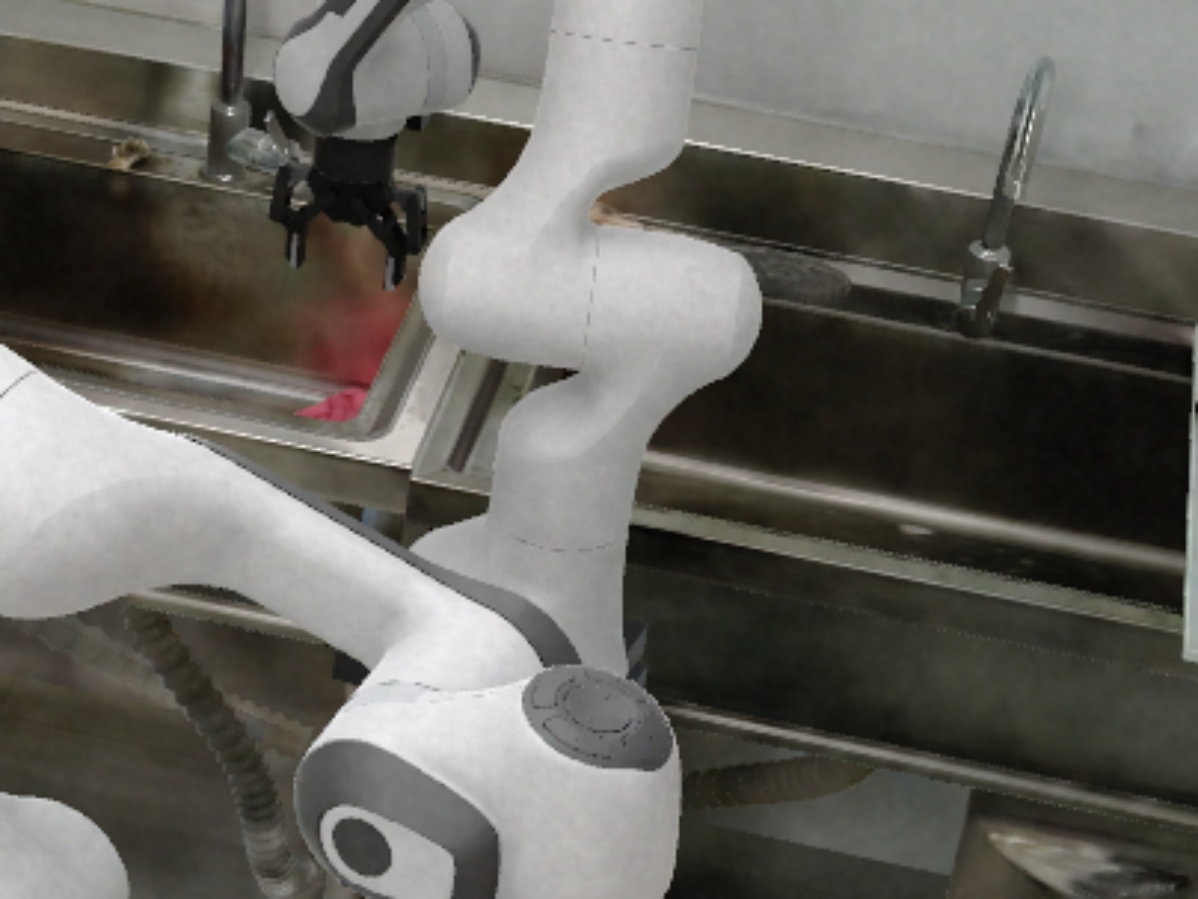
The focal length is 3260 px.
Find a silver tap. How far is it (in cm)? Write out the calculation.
Position in the image: (223, 140)
Edges: (233, 180), (241, 104)
Size in pixels = sqrt((241 - 233)^2 + (180 - 104)^2) = 76 px
True size: about 8.3 cm
Distance = focal length * true size / size in pixels = 3260 * 8.3 / 76 = 356.0 cm
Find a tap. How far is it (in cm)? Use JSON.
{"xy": [977, 327], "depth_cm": 318.8}
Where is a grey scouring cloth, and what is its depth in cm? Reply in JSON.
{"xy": [772, 265], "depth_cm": 327.4}
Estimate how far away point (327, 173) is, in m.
2.93
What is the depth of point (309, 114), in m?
2.76
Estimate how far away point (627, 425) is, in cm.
244.5
